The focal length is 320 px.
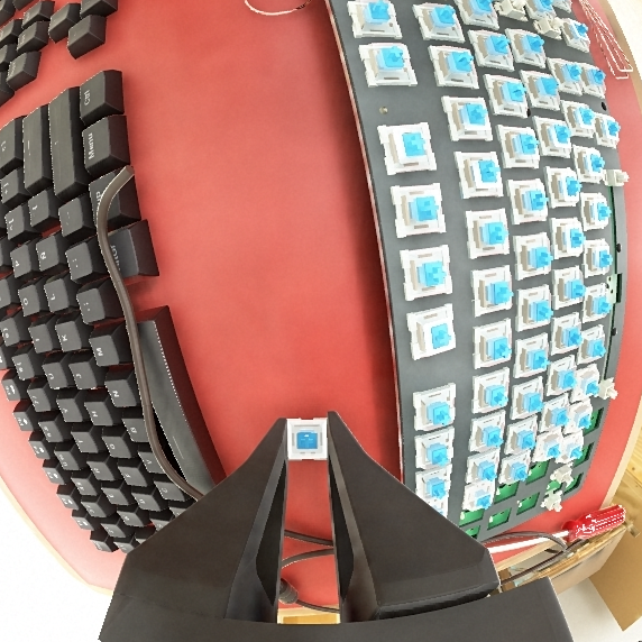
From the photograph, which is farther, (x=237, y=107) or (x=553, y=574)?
(x=553, y=574)

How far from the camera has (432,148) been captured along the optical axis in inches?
3.33

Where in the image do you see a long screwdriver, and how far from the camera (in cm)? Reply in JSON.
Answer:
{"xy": [584, 524], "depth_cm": 15.9}

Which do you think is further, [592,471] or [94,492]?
[592,471]

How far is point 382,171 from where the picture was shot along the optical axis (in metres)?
0.086

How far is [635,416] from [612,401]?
5.1cm

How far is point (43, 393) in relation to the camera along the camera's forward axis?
0.113 metres

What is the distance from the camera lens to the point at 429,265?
87 mm

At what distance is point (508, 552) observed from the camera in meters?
0.175

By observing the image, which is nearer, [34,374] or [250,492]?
[250,492]

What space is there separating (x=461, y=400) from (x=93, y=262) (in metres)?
0.147

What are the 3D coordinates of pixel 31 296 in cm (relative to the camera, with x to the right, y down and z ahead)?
(-12.7, -1.0, 10.2)

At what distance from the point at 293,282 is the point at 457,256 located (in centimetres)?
5.7

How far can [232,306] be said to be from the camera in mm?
117

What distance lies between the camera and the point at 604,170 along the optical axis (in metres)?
0.088

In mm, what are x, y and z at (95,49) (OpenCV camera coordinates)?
(-101, -121, 82)

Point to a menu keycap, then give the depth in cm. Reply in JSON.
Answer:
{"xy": [99, 161], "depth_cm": 8.9}

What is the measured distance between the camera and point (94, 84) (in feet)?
0.263

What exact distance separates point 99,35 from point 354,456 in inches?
7.43
